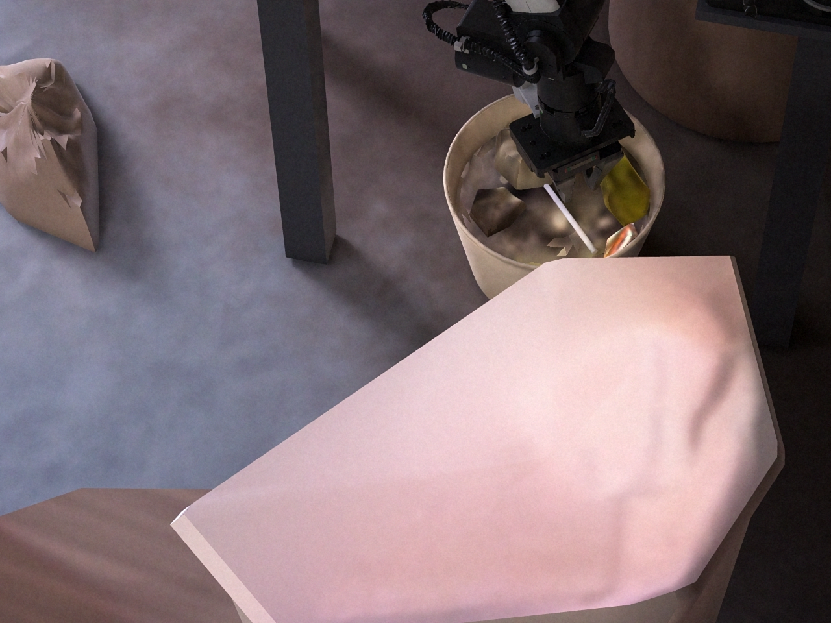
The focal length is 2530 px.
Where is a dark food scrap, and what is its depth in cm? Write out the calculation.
Location: (493, 210)
Opposite edges: (478, 227), (508, 190)
Apparent size = √((508 - 478)² + (227 - 190)²) = 48 px
Physical size ≈ 4.7 cm
Depth = focal length · physical size / apparent size = 2530 · 4.7 / 48 = 247.7 cm
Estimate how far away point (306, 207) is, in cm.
244.2
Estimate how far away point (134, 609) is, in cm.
206.2
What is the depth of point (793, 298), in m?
2.384
